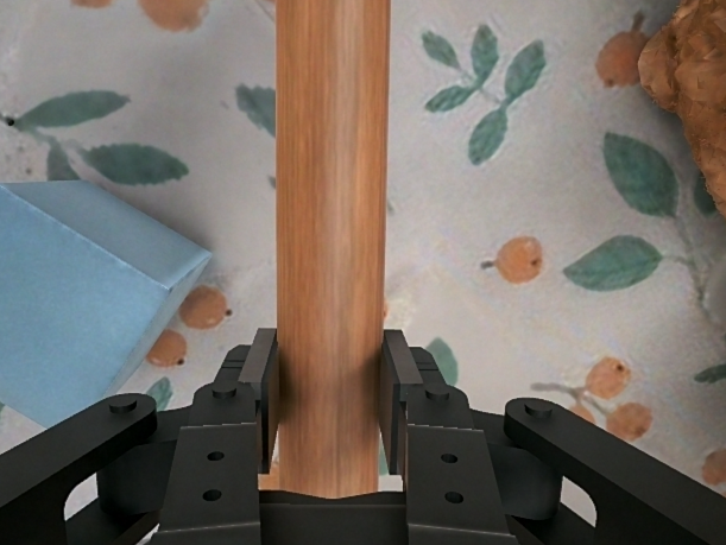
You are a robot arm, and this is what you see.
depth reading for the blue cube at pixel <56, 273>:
18.5 cm.
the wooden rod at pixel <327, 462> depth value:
14.0 cm.
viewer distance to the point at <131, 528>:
10.1 cm.
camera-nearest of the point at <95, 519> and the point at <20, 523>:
The point at <20, 523>.
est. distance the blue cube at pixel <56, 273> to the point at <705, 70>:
23.9 cm.
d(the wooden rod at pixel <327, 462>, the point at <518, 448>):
5.3 cm.
